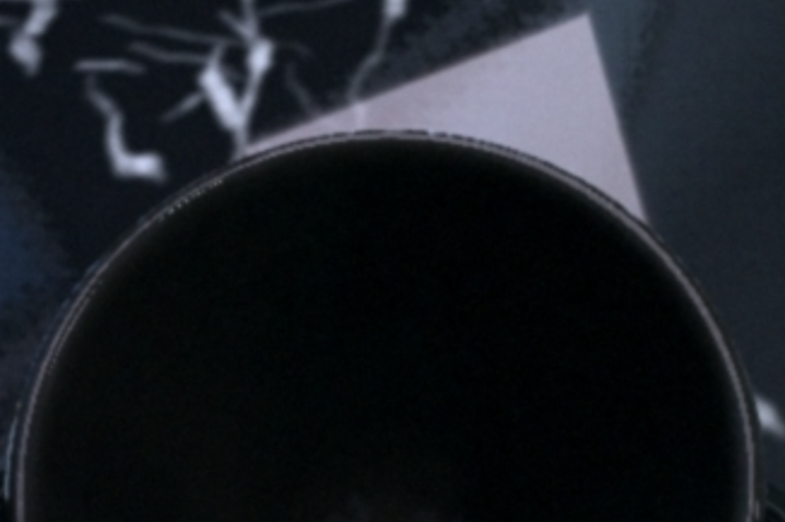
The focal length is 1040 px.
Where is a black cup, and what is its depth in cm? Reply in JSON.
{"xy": [246, 443], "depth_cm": 15.8}
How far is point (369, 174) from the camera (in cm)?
13.2
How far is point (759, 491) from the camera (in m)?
0.104
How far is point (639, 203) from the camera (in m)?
0.230
